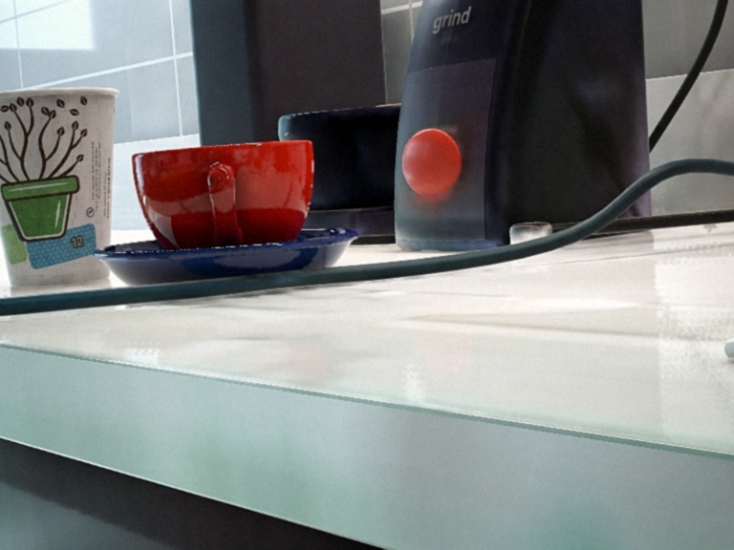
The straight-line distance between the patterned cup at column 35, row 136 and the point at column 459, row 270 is 10.1 inches.
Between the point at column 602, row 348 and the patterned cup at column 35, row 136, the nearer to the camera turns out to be the point at column 602, row 348.
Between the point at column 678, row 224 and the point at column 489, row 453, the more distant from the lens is the point at column 678, row 224.
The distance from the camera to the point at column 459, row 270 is 25.0 inches.
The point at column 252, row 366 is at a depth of 14.3 inches.
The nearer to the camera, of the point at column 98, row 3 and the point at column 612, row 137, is the point at column 612, row 137.
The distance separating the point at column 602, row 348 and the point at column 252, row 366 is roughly 4.0 inches.
